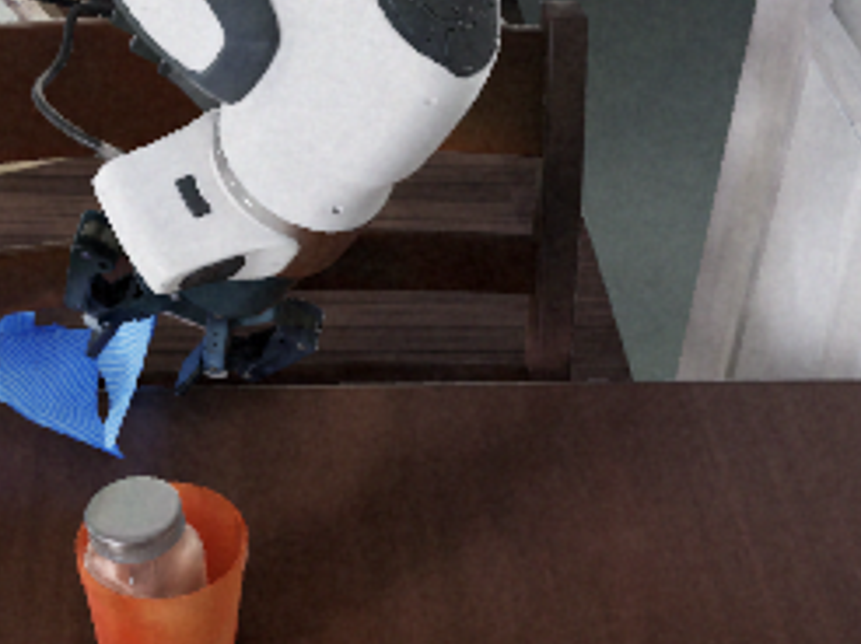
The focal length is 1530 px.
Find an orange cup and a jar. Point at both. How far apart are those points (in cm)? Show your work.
Orange cup: at (148, 631), depth ≈ 69.4 cm
Jar: at (166, 579), depth ≈ 69.0 cm
Offset across the image ≈ 2.6 cm
Depth offset = 69.4 - 69.0 = 0.4 cm
Straight-line distance = sqrt(offset across the image^2 + depth offset^2) = sqrt(2.6^2 + 0.4^2) = 2.6 cm
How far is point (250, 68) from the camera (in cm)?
65.3
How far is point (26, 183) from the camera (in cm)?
241.5
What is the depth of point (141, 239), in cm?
68.4
